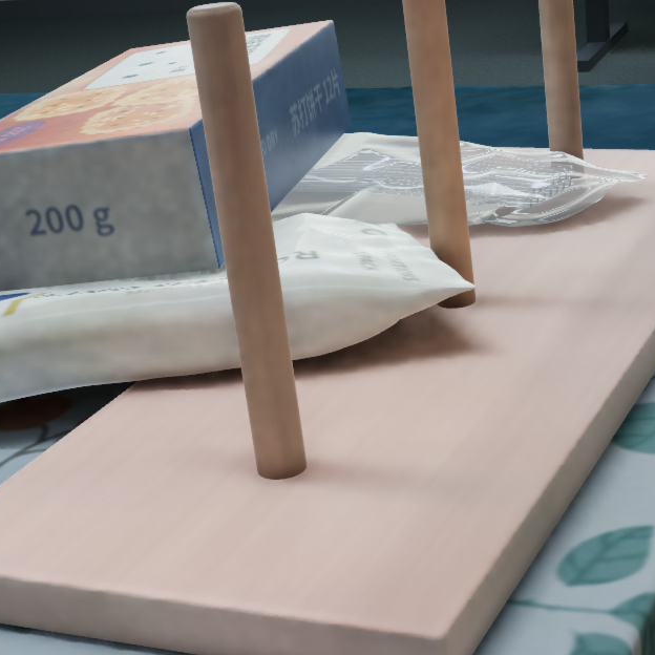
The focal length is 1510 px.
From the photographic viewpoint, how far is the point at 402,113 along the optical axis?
872 mm

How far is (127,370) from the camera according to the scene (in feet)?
1.548

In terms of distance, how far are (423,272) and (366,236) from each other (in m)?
0.044

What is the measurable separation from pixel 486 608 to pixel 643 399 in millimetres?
138

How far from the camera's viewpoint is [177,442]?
434 mm

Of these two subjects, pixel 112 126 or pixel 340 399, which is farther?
pixel 112 126

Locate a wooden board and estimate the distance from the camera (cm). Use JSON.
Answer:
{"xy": [185, 537], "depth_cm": 37.8}

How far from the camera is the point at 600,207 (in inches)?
23.71

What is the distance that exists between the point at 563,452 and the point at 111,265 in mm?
183

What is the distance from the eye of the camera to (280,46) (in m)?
0.619

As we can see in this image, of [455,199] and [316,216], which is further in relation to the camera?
[316,216]

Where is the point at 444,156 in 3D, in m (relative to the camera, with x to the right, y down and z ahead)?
(0.038, -0.056, 0.494)

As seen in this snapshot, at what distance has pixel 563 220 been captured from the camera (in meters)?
0.591

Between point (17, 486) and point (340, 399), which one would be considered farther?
point (340, 399)

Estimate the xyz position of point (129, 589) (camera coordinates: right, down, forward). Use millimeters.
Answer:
(-47, 62, 357)

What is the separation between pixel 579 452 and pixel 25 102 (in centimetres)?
70.2

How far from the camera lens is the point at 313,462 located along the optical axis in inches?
16.18

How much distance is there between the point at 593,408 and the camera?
1.387 ft

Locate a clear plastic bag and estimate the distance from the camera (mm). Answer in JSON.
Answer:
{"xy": [488, 180], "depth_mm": 581}
